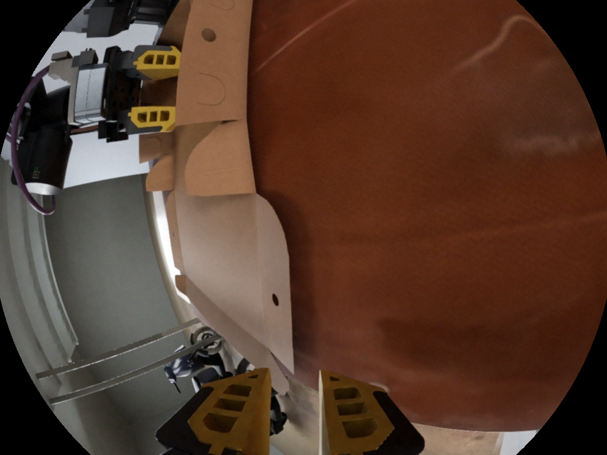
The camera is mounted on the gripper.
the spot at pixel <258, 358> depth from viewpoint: 16.5cm.
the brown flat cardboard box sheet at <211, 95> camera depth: 9.7cm.
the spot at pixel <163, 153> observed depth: 22.5cm.
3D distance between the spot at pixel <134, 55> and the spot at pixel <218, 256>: 21.4cm.
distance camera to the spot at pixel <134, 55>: 10.7cm.
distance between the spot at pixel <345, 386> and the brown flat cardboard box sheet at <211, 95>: 15.9cm.
